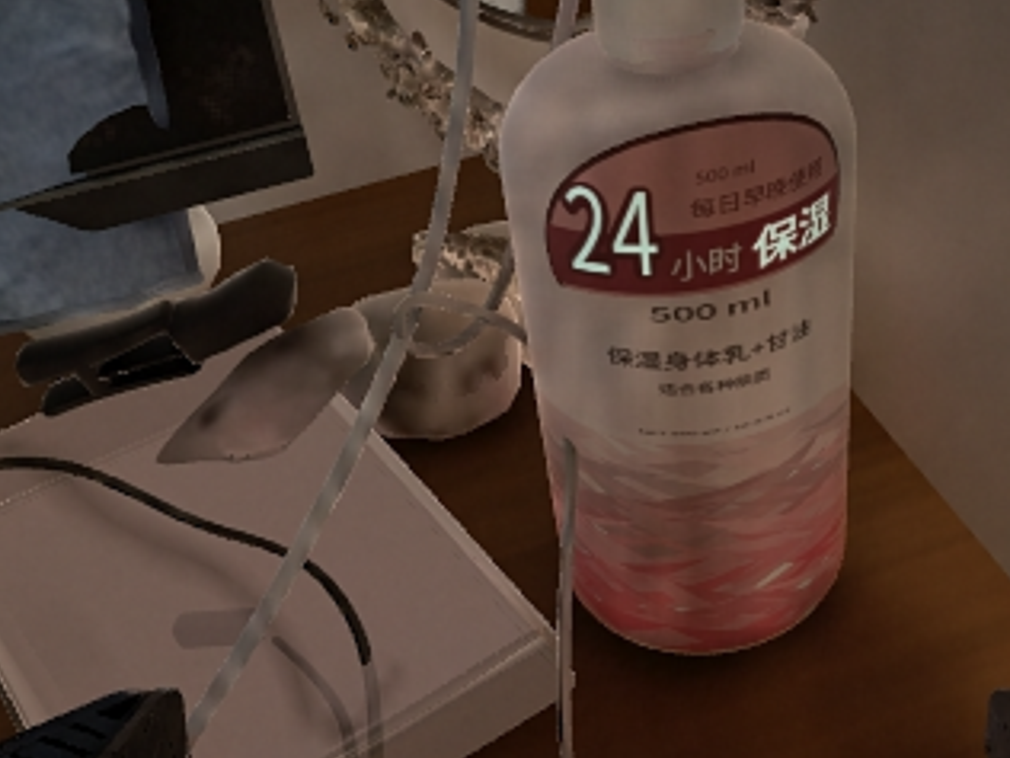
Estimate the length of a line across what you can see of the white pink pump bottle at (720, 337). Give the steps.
Actual span ~ 6.3 cm
Edge pixels: (527, 337), (850, 337)
Apparent span = 850 - 527 = 323 px
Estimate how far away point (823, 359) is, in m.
0.250
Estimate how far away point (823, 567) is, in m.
0.286
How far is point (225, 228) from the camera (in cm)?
45.1
